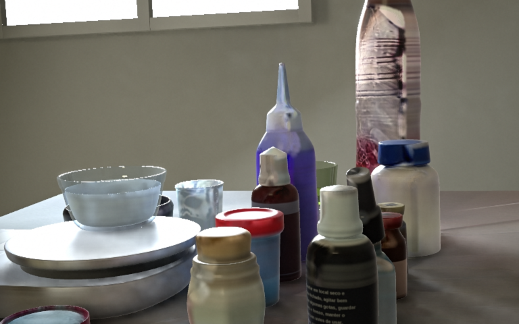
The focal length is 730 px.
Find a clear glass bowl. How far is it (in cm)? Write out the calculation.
Position in the image: (103, 191)
Edges: (65, 201), (161, 196)
Size in pixels = sqrt((161 - 65)^2 + (201 - 196)^2) = 96 px
True size ≈ 7.1 cm
Depth = focal length * true size / size in pixels = 730 * 7.1 / 96 = 54.0 cm
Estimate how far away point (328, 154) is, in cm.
221.3
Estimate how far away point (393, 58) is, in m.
0.639
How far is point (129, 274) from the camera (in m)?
0.475
